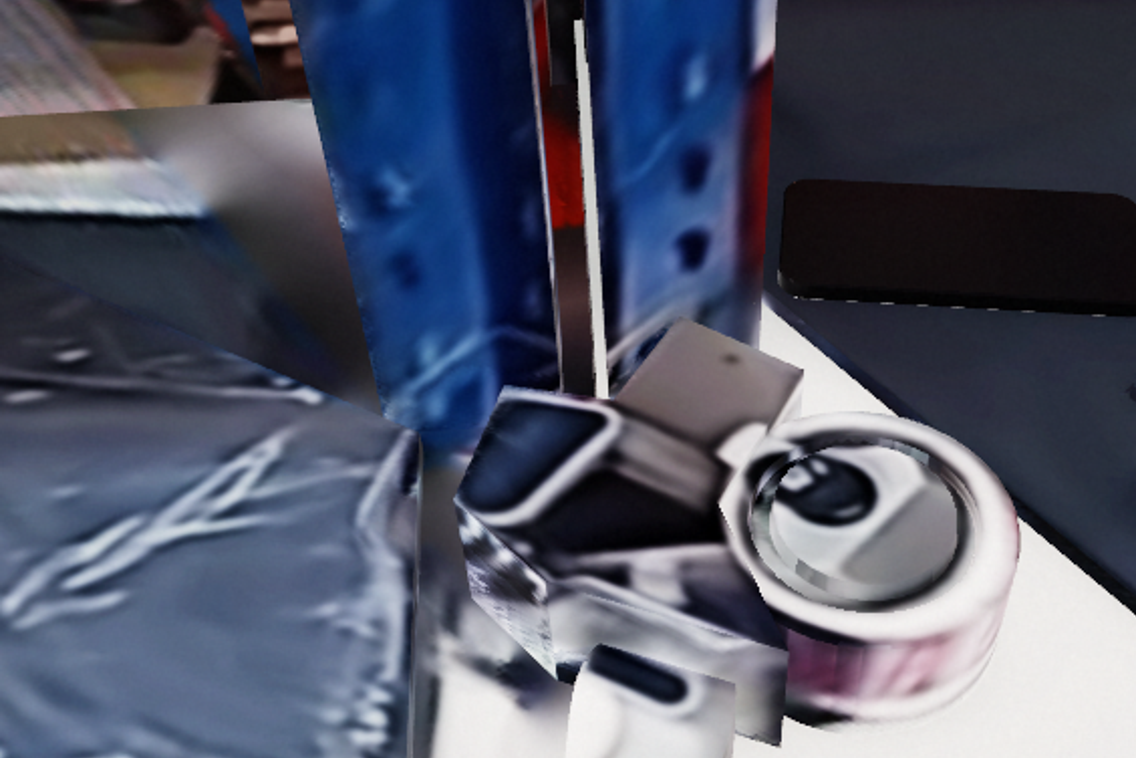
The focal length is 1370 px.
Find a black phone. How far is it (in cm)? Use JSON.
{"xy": [1036, 263], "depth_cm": 59.3}
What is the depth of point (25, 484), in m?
0.525
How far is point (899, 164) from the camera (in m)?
0.663
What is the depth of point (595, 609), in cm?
43.2
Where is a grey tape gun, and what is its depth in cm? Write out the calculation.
Pixel: (641, 597)
Edge pixels: (517, 643), (1015, 510)
Apparent span = sqrt((1015 - 517)**2 + (643 - 510)**2) = 515 px
True span ~ 17.3 cm
Distance from the camera = focal length * true span / apparent span = 1370 * 17.3 / 515 = 46.0 cm
